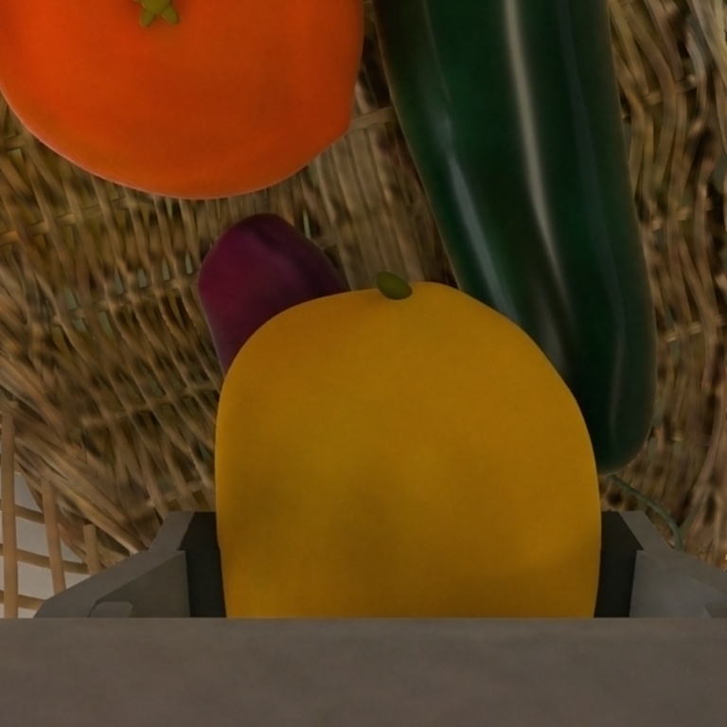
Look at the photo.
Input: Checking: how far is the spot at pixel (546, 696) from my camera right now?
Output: It's 84 mm away.
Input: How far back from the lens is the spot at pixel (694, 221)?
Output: I'd estimate 181 mm.
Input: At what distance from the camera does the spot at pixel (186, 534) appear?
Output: Maybe 137 mm.
